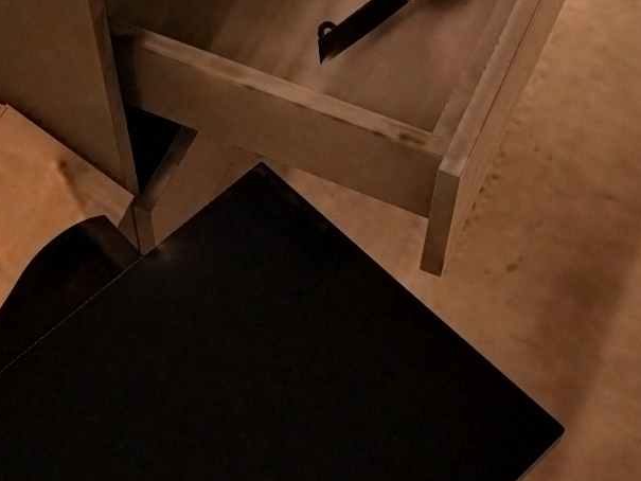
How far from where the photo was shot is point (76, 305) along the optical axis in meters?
0.874

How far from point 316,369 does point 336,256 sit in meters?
0.077

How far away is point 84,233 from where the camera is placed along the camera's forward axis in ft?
2.951

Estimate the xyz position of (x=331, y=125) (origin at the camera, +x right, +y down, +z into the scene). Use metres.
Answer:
(0.009, -0.096, 1.172)

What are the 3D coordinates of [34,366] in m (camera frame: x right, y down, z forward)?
(-0.170, 0.075, 0.831)

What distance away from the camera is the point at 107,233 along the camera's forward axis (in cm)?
90.0

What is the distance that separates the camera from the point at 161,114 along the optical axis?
1.276 meters

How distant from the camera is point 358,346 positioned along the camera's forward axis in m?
0.841

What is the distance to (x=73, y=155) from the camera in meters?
1.309

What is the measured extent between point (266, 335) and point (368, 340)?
0.199ft

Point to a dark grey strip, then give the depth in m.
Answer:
[377,9], 1.268 m

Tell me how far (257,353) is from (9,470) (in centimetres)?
15.9

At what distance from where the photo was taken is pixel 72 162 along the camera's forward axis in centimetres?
130.7

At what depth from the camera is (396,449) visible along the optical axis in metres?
0.809
